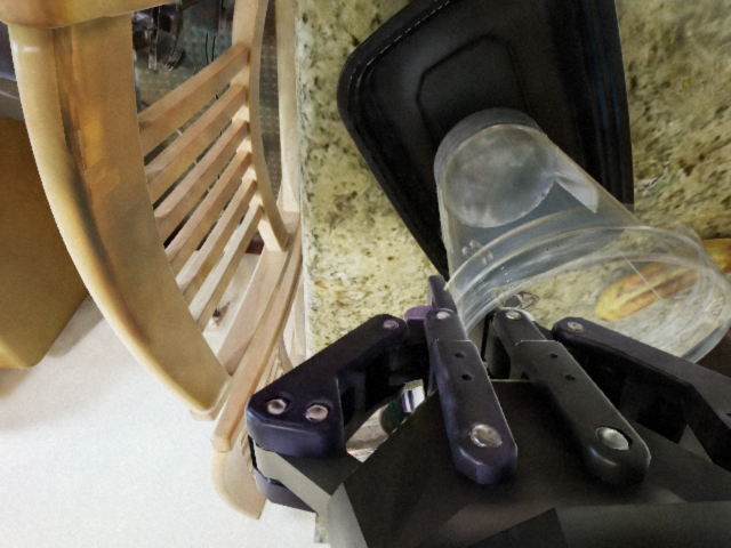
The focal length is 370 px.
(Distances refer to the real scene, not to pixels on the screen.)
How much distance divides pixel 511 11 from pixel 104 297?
1.144ft

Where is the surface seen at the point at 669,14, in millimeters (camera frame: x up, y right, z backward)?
(157, 184, -222)

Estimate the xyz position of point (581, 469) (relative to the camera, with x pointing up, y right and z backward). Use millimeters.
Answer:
(-38, 42, -72)

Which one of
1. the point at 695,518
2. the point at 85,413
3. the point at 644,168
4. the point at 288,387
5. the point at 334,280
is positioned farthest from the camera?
the point at 85,413

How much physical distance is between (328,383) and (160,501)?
105.7cm

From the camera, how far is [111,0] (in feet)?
0.631

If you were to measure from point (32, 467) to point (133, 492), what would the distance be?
0.263 m

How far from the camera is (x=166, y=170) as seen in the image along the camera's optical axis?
322 millimetres

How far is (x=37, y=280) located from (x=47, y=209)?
20.1 centimetres

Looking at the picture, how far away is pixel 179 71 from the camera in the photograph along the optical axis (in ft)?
1.973

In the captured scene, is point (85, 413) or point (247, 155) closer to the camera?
point (247, 155)

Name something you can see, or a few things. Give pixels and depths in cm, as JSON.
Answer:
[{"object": "chair", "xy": [91, 129], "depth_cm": 21.6}]

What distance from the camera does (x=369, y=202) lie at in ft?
1.039

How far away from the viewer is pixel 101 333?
1183 millimetres

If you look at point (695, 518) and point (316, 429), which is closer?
point (695, 518)

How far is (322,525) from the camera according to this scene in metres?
0.858

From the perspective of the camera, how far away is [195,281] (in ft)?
1.372

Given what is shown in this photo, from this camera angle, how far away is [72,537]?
81.7 centimetres
